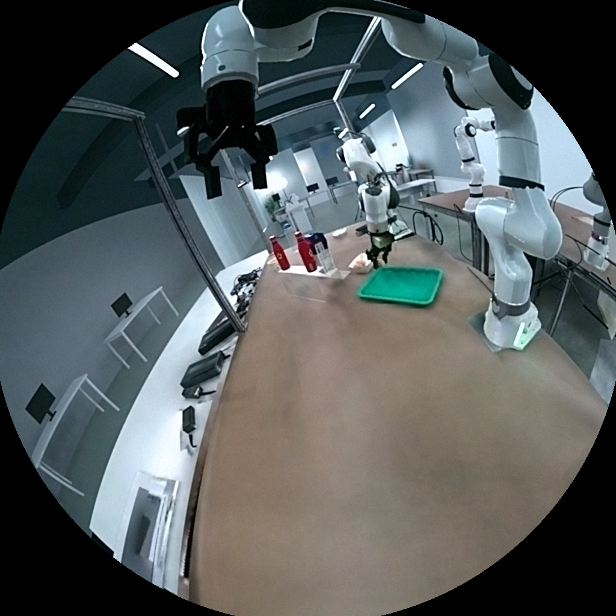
Could you figure out which of the power supply at (198, 368) and the clear stand at (300, 287) is farther away?
the clear stand
Checking: how far is the green tray at (399, 278) from my camera right now?
around 92.9 centimetres
Find the distance between the spot at (482, 335) and the camera.
around 50.8 centimetres
Is the distance from the camera to the grey rectangular panel at (156, 500) greater than the distance to the spot at (471, 437)? Reply YES or NO.
YES
